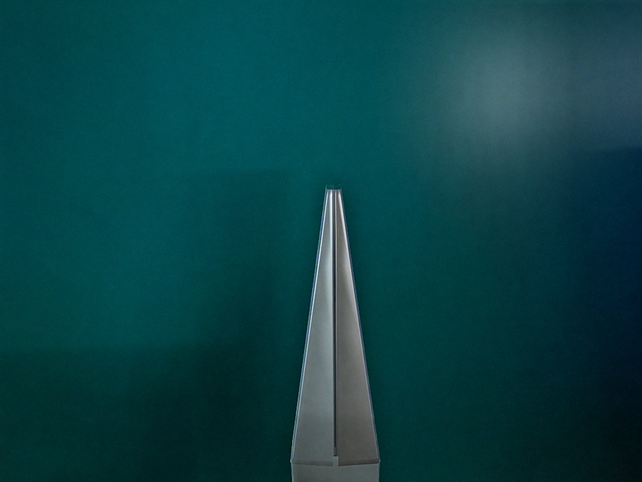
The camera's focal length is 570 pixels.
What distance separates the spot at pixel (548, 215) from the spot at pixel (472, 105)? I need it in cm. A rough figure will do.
3
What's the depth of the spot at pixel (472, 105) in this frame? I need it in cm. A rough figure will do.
11
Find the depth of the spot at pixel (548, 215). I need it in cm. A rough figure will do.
12
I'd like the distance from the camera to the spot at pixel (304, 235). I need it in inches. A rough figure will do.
5
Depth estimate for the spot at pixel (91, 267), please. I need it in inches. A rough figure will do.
5
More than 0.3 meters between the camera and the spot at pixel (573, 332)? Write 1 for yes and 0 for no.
0
